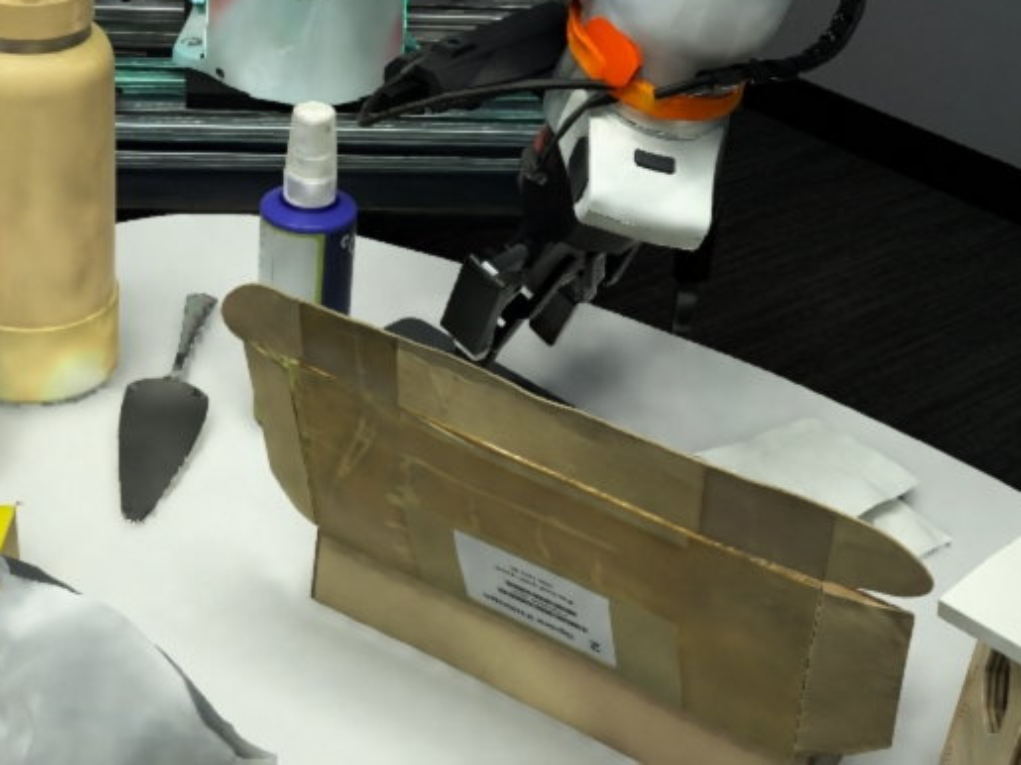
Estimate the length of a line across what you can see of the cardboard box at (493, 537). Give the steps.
Real size: about 30.6 cm
Edges: (266, 446), (899, 700)
Size in pixels = sqrt((899 - 266)^2 + (700 - 446)^2) = 682 px
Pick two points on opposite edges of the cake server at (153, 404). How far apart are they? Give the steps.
Real size: about 4.7 cm
Edges: (122, 397), (206, 417)
Size in pixels = sqrt((206 - 122)^2 + (417 - 397)^2) = 86 px
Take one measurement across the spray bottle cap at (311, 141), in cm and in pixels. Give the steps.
Real size: about 4.1 cm
Edges: (311, 101), (311, 181)
Size in pixels = 181 - 101 = 80 px
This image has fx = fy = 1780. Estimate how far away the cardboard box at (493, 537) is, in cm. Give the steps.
Distance from the camera = focal length * real size / size in pixels = 1780 * 30.6 / 682 = 79.9 cm
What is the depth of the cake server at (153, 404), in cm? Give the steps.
Distance from the camera = focal length * real size / size in pixels = 1780 * 4.7 / 86 = 97.3 cm
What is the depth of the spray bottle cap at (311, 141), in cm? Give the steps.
Distance from the camera = focal length * real size / size in pixels = 1780 * 4.1 / 80 = 91.2 cm
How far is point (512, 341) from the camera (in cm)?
110.3
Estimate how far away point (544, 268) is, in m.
0.942
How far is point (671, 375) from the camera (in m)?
1.089
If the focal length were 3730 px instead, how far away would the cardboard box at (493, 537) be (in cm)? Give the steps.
Distance from the camera = focal length * real size / size in pixels = 3730 * 30.6 / 682 = 167.4 cm
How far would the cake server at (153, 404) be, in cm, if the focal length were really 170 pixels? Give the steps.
Distance from the camera = focal length * real size / size in pixels = 170 * 4.7 / 86 = 9.3 cm
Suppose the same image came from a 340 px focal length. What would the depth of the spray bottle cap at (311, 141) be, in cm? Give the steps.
Distance from the camera = focal length * real size / size in pixels = 340 * 4.1 / 80 = 17.4 cm
